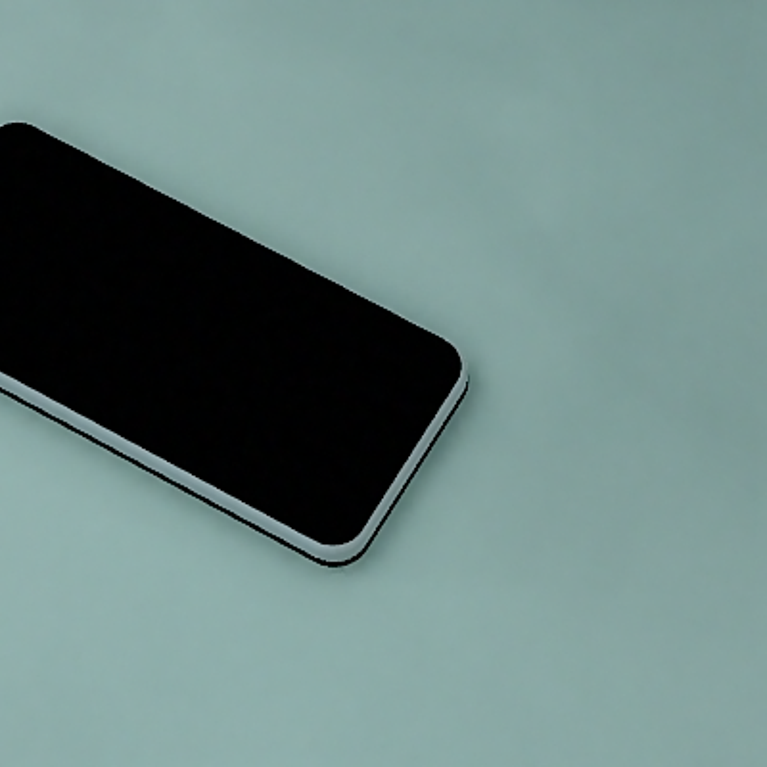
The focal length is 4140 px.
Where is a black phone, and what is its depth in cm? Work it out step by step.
Position in the image: (254, 363)
Edges: (113, 453), (233, 229)
Apparent size = √((233 − 113)² + (453 − 229)²) = 254 px
True size ≈ 7.2 cm
Distance = focal length × true size / apparent size = 4140 × 7.2 / 254 = 117.4 cm
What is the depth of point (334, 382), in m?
1.108
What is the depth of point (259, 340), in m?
1.115
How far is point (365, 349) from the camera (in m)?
1.112
